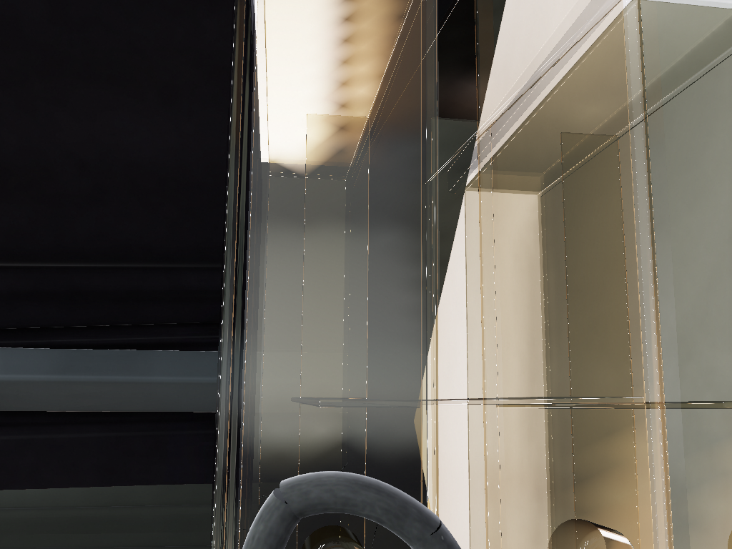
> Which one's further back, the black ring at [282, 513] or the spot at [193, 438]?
The spot at [193, 438].
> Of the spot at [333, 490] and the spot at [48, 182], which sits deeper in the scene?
The spot at [48, 182].
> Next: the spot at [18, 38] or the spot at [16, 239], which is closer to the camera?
The spot at [18, 38].
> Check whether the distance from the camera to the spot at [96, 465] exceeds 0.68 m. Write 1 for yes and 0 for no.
1
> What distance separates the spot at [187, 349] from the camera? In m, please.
~1.49 m.
